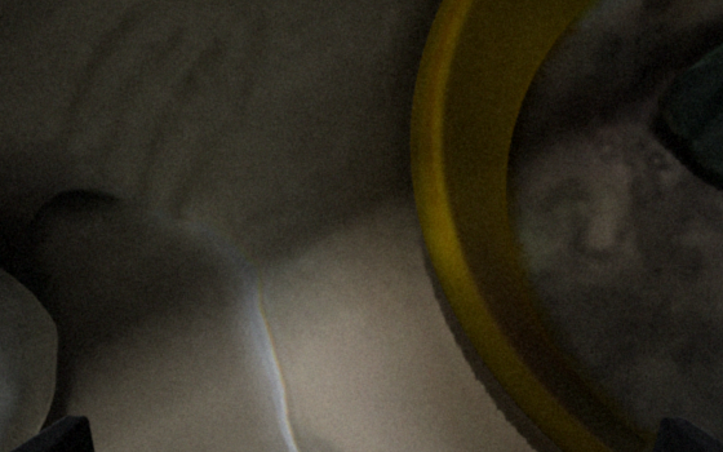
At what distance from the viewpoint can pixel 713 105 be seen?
295mm

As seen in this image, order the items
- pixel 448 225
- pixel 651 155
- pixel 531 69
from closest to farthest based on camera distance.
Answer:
pixel 448 225
pixel 651 155
pixel 531 69

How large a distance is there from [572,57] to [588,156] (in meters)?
0.054

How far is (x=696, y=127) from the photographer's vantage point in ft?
0.981

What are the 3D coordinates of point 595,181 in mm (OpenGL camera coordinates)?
(101, 19, -328)

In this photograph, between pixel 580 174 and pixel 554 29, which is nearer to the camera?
pixel 580 174

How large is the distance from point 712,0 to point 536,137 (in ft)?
0.334

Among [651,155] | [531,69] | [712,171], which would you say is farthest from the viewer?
[531,69]

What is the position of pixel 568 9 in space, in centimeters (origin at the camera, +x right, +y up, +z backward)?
(9.8, 10.3, -36.2)

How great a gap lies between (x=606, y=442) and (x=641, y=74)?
7.12 inches

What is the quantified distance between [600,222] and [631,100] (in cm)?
6.1

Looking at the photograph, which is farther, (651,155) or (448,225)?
(651,155)

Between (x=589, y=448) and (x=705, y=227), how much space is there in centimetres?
12.7

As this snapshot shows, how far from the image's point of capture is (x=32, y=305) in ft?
0.985

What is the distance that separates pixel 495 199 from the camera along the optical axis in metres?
0.328

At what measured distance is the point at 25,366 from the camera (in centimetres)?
28.8

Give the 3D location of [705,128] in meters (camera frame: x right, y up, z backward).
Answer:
(0.134, 0.038, -0.296)

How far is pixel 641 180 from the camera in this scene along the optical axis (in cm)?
32.2

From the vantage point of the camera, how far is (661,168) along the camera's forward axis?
1.055 ft

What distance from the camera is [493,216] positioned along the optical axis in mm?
322

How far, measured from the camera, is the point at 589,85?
349mm

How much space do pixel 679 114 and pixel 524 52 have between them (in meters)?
0.079
